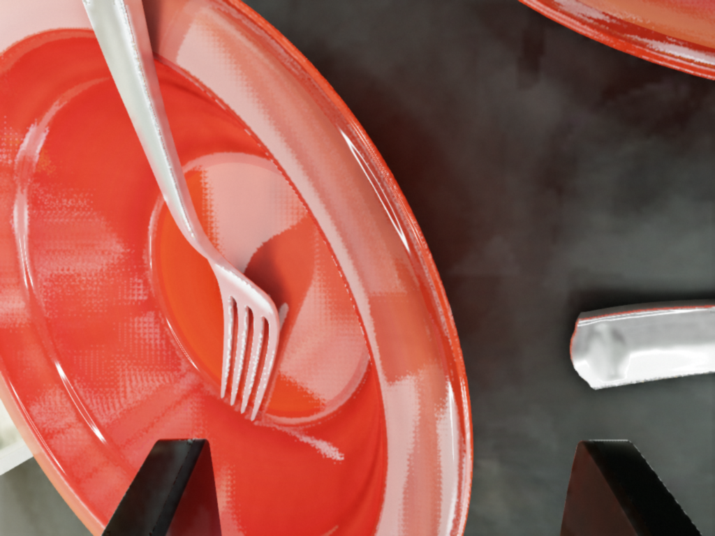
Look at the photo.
* **the silver fork along-axis offset from the fingertips:** 3.2 centimeters.
* **the silver utensil at (649,348) distance from fingertips:** 6.3 centimeters.
* **Fingers up or down in cam image for the silver fork:** Up.
* **jaw alignment to the surface at (491,280):** Right 2.8 centimeters, up 1.1 centimeters.
* **TCP aim correction toward the surface at (592,63):** Right 4.1 centimeters, up 6.0 centimeters.
* **the surface at (241,346) left/right of gripper:** Left.
* **TCP lateral offset to the silver fork:** Left 4.4 centimeters.
